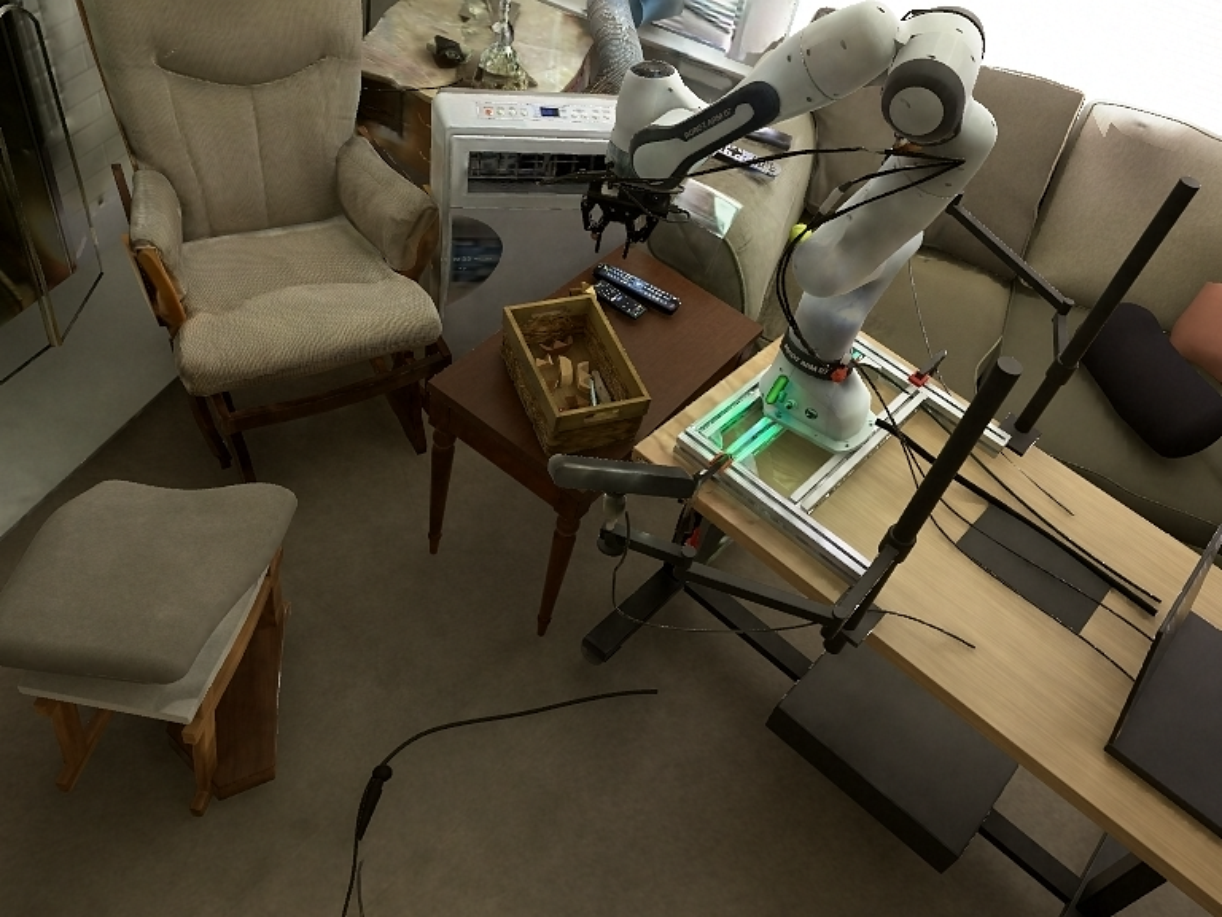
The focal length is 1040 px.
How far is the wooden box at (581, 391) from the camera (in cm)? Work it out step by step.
Real size ≈ 32.4 cm
Opposite edges: (541, 300), (607, 447)
Size in pixels = √((607 - 541)² + (447 - 300)²) = 161 px
Depth = focal length · real size / size in pixels = 1040 · 32.4 / 161 = 209.3 cm
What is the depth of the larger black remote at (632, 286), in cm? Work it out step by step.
Real size ≈ 21.1 cm
Opposite edges: (593, 267), (677, 309)
Size in pixels = √((677 - 593)² + (309 - 267)²) = 94 px
Depth = focal length · real size / size in pixels = 1040 · 21.1 / 94 = 233.4 cm
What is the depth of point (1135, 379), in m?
2.441
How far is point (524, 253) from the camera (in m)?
2.414
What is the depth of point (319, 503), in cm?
250.8
